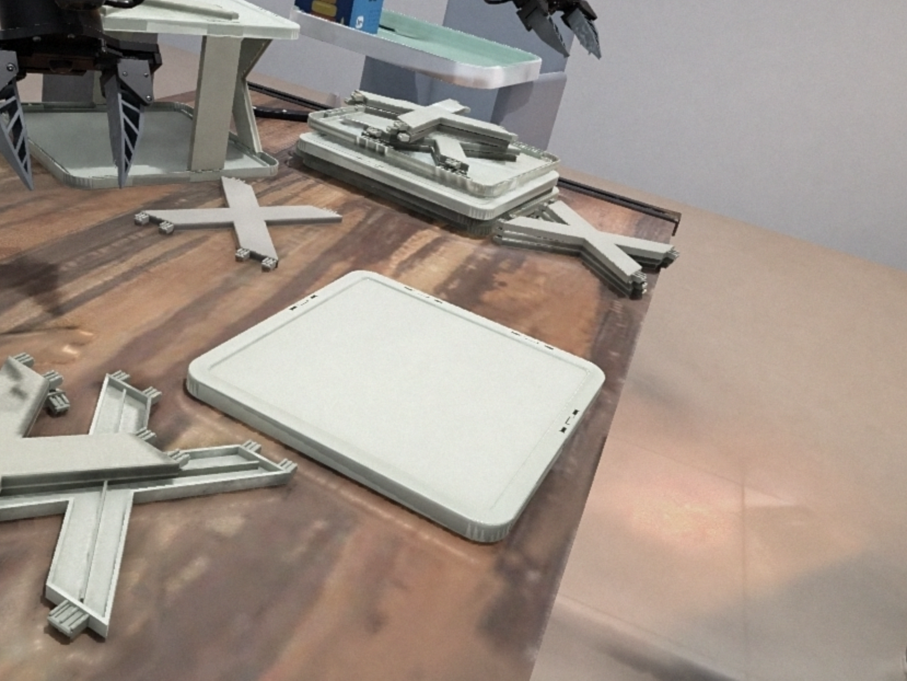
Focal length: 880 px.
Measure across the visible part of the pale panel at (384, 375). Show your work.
Real size ≈ 24.3 cm
Endpoints: (271, 316), (553, 463)
Size in pixels = √((553 - 271)² + (463 - 316)²) = 318 px
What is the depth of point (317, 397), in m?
0.60
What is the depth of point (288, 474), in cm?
52.8
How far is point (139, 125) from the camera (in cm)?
62.1
